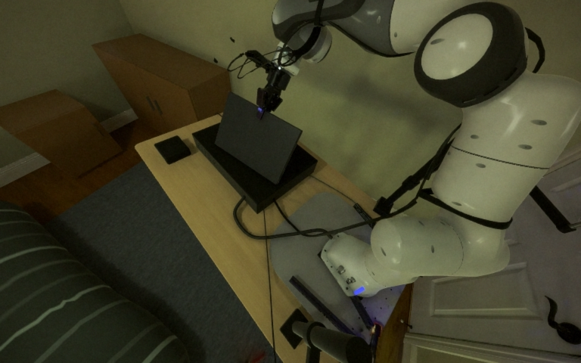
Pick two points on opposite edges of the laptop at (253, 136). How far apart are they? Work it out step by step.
Physical span ≈ 23.1 cm
Opposite edges: (240, 161), (267, 111)
Span in the image = sqrt((267 - 240)^2 + (161 - 111)^2) = 57 px
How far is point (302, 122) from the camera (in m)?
1.602
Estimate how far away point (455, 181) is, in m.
0.285
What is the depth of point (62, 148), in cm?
148.5
